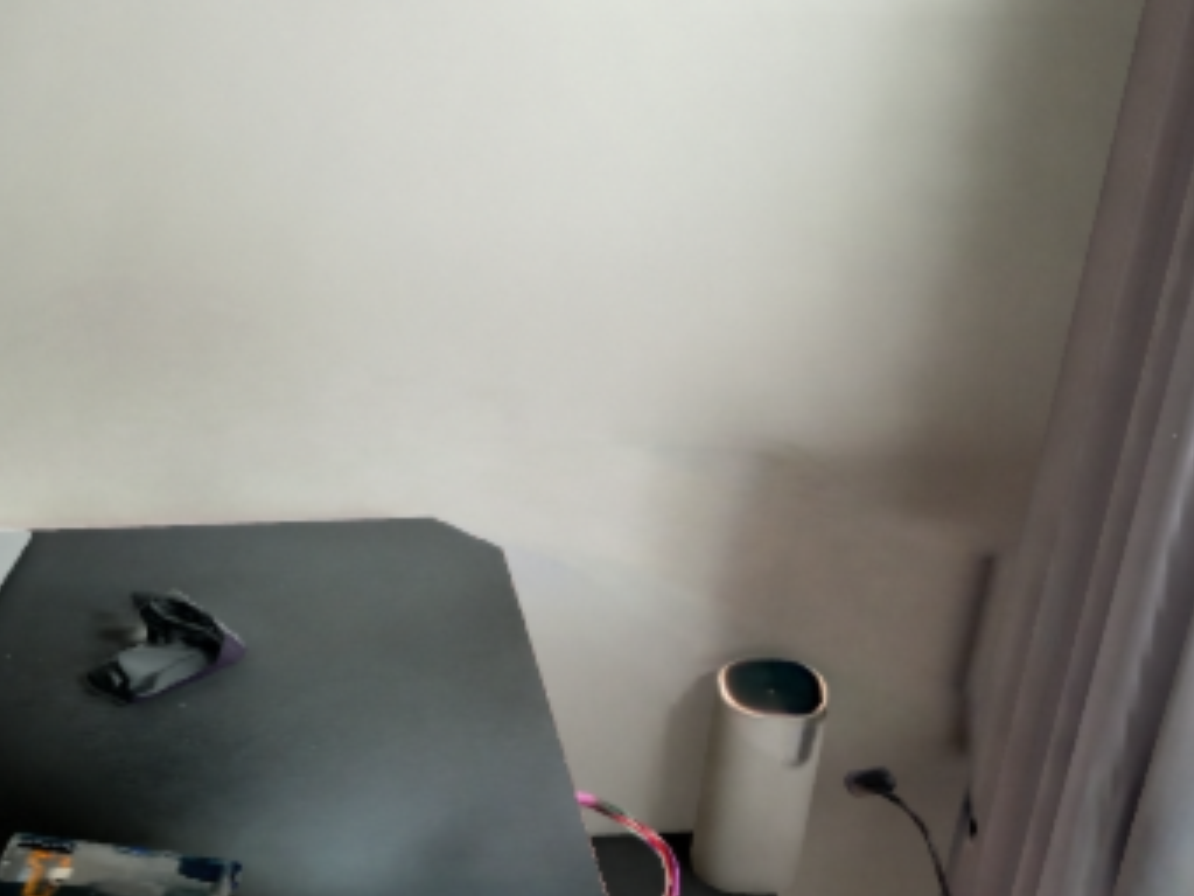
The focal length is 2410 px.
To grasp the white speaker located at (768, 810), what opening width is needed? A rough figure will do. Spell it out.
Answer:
Nine centimetres
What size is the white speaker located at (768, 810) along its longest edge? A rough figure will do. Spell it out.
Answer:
Twenty-one centimetres
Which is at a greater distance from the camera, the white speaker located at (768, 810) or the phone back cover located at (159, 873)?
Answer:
The white speaker
